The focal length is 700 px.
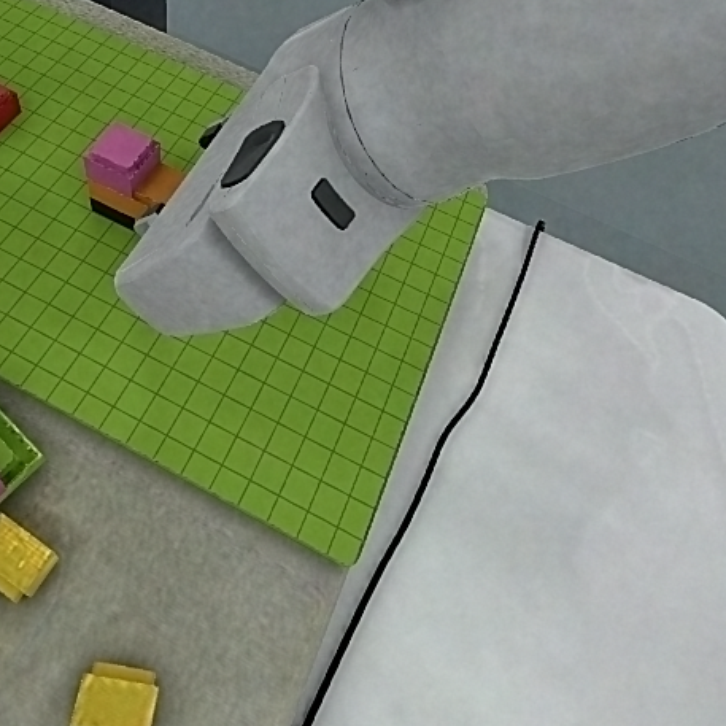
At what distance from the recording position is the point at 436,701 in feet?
1.343

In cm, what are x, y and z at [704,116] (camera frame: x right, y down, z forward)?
(9.6, -7.2, 20.0)

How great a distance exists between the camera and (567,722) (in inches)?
16.60

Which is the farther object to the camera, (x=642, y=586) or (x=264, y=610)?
(x=642, y=586)

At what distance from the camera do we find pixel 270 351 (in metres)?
0.399

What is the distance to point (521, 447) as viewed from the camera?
474mm

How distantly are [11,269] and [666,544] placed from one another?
16.27 inches

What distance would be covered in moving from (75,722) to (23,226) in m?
0.250

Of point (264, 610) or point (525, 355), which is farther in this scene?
point (525, 355)

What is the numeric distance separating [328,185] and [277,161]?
2.2 cm

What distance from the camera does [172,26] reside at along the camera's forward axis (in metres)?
1.501

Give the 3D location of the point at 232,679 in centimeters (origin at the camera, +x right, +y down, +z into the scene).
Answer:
(-6.1, 13.1, 34.7)

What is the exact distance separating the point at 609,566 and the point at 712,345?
0.184 metres

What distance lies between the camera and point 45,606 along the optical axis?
338 mm

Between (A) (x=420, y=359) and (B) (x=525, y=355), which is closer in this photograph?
(A) (x=420, y=359)

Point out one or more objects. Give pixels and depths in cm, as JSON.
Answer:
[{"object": "yellow toy brick", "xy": [24, 558], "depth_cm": 32.7}]

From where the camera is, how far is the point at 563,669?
43.1 centimetres

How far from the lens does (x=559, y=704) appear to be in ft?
1.390
